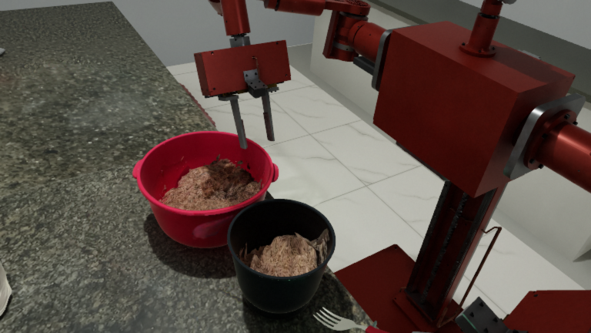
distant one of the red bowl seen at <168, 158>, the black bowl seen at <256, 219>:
The red bowl
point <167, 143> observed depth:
101 centimeters
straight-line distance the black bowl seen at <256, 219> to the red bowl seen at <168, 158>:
31 centimeters
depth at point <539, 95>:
72 centimeters
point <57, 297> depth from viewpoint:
84 centimeters
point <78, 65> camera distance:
164 centimeters
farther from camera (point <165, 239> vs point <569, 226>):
Point <569, 226>
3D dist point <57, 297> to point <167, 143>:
39 centimeters
